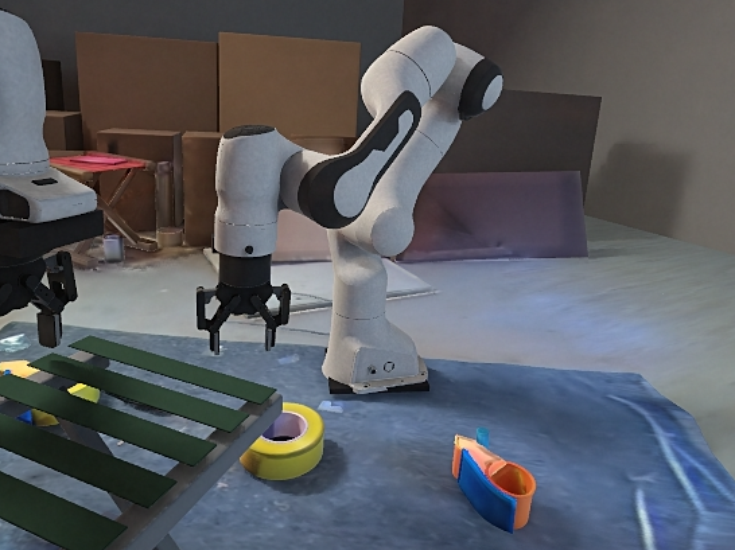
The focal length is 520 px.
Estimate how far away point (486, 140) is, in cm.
213.9
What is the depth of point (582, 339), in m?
1.374
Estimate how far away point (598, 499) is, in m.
0.795
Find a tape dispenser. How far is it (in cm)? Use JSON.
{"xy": [483, 472], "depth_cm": 75.8}
